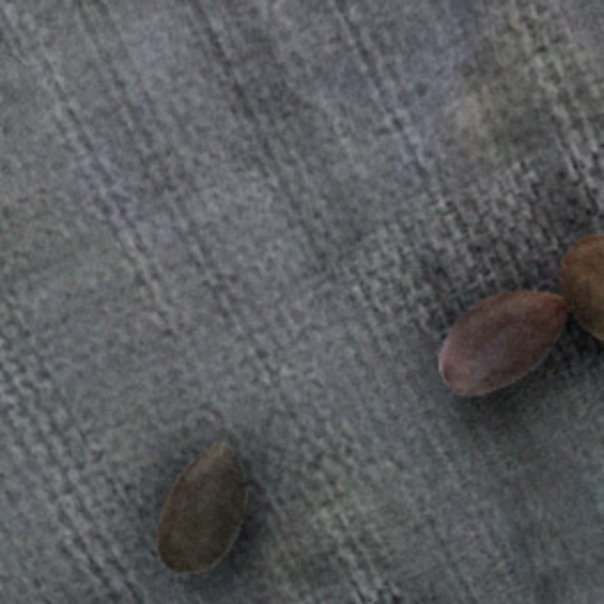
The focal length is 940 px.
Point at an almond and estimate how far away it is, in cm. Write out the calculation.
Location: (191, 504)
Edges: (179, 573), (229, 449)
Span in the image = √((229 - 179)² + (573 - 449)²) = 134 px
True span ≈ 1.9 cm
Depth = focal length × true span / span in the image = 940 × 1.9 / 134 = 13.3 cm
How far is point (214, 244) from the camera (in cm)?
12.9
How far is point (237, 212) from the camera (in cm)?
12.8
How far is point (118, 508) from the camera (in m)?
0.135
